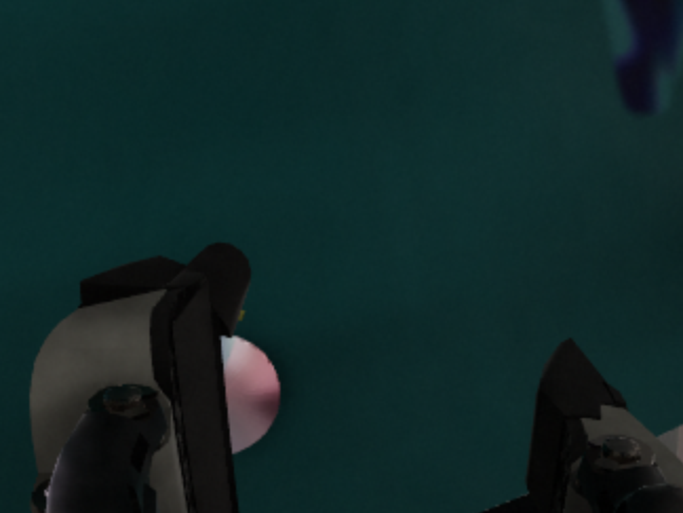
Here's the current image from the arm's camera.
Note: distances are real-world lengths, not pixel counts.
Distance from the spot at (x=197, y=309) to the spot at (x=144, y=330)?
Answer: roughly 13 millimeters
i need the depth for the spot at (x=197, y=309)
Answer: Roughly 103 millimeters from the viewpoint.
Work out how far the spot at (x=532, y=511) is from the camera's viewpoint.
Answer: I'd say 722 millimeters.
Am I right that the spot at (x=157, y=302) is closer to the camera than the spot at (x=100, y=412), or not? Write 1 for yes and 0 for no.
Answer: 0
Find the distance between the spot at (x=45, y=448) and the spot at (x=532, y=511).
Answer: My estimate is 729 millimeters.
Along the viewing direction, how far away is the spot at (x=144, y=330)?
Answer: Approximately 91 millimeters.
